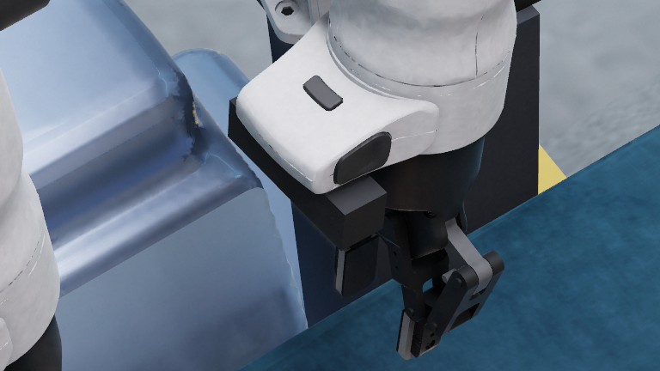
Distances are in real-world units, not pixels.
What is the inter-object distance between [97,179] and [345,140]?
0.485m

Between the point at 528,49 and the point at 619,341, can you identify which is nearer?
the point at 619,341

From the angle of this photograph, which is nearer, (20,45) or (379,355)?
(379,355)

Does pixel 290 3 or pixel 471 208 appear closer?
pixel 290 3

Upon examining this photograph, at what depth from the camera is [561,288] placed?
4.643 ft

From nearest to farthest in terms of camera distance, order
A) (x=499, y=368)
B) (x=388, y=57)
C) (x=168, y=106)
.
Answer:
(x=388, y=57) < (x=499, y=368) < (x=168, y=106)

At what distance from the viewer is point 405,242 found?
115.0 centimetres

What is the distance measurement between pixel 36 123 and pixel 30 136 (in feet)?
0.036

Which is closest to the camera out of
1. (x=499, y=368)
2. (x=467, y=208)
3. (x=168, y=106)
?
(x=499, y=368)

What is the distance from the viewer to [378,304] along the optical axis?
1.417 meters

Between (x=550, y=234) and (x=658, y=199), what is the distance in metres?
0.074

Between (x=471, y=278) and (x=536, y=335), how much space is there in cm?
28.2

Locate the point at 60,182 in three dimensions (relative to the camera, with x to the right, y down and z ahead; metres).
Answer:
(-0.174, -0.002, 1.483)

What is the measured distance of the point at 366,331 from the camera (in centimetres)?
140.5

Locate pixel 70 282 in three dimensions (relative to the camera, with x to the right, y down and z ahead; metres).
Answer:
(-0.171, 0.064, 1.510)

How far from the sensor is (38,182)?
58.07 inches

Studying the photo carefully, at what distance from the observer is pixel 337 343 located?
55.17 inches

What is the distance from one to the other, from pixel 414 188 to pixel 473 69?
0.084 meters

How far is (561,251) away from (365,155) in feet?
1.322

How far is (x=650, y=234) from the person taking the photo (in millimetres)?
1436

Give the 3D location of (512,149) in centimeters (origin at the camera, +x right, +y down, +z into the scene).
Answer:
(13.2, -2.6, 165.7)

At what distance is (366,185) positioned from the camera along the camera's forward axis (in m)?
1.063

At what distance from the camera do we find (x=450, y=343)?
1396mm
